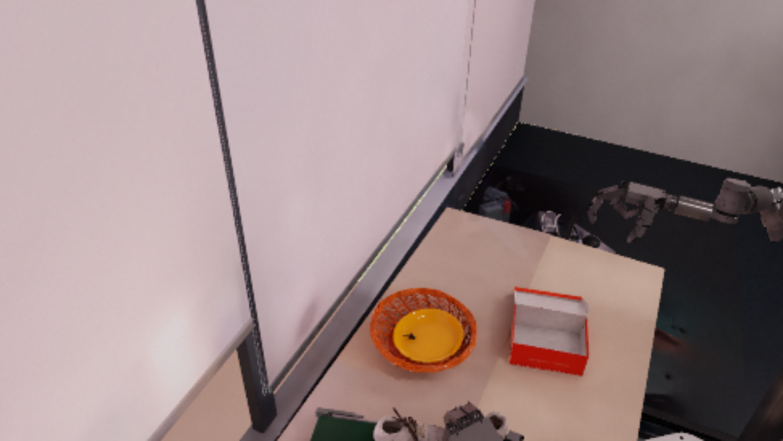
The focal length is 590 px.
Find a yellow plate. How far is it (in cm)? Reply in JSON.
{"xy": [434, 330], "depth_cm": 170.0}
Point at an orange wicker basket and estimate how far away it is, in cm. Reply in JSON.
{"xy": [386, 351], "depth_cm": 155.0}
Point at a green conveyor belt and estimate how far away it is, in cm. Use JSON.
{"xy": [338, 438], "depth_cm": 134.0}
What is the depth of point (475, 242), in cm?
207.6
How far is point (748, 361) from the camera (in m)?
2.70
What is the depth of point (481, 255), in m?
2.02
